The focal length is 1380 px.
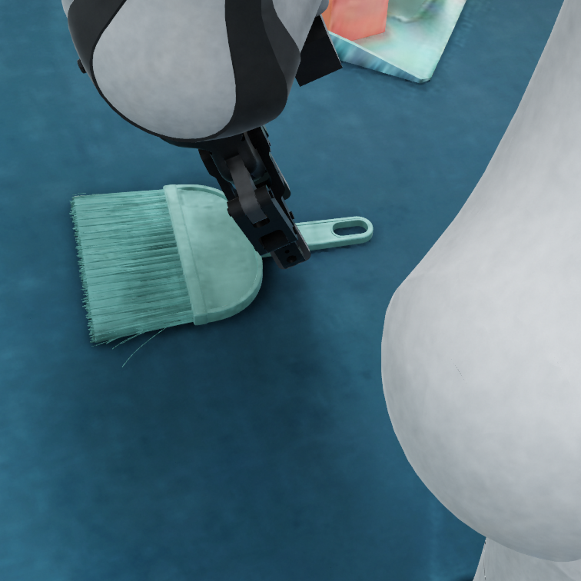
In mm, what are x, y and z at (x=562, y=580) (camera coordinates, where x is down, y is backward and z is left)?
(107, -509, -101)

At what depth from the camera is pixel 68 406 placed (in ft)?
2.662

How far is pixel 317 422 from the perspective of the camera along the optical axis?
809 mm

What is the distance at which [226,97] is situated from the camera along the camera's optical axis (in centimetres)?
57.5

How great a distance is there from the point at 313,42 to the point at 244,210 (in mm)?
105

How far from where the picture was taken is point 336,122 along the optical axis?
98.7 centimetres

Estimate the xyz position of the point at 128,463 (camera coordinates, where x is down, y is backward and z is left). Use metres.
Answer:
(0.098, -0.786, 0.092)

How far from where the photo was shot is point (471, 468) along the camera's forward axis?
0.372m

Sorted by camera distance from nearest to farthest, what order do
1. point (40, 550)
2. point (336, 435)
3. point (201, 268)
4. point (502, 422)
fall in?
point (502, 422)
point (40, 550)
point (336, 435)
point (201, 268)

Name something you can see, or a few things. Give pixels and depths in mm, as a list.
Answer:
- green hand broom [176, 253]: 887 mm

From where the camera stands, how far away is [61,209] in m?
0.920

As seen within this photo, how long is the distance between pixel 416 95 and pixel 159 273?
25.9 cm

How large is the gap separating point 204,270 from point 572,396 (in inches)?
21.30

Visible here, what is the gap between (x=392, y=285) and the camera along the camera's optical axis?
884 mm

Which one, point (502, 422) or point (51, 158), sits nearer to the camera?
point (502, 422)

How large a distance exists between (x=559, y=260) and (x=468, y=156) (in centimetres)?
61.9

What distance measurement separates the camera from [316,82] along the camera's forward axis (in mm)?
1016

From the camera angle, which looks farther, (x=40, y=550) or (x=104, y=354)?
(x=104, y=354)
